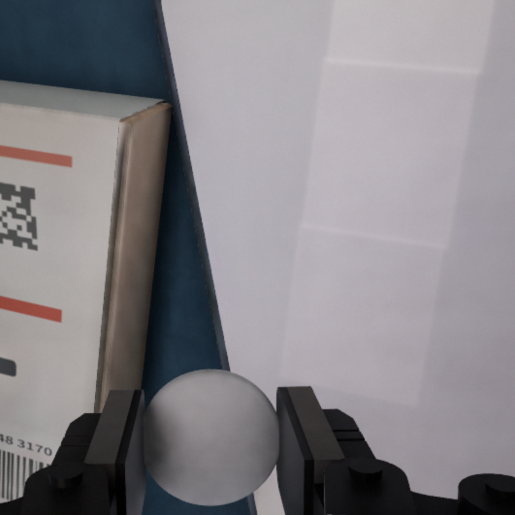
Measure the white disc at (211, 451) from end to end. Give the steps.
Real size: about 2.9 cm
Edge pixels: (211, 369), (211, 506)
Size in the image = 506 - 369 = 137 px
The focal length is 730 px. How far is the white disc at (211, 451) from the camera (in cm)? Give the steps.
Distance from the camera = focal length * real size / size in the image = 730 * 2.9 / 137 = 15.5 cm
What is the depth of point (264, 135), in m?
0.240
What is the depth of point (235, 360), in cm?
25.8
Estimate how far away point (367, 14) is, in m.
0.223
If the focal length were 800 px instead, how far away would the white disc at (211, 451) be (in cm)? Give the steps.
Distance from the camera = focal length * real size / size in the image = 800 * 2.9 / 137 = 16.9 cm
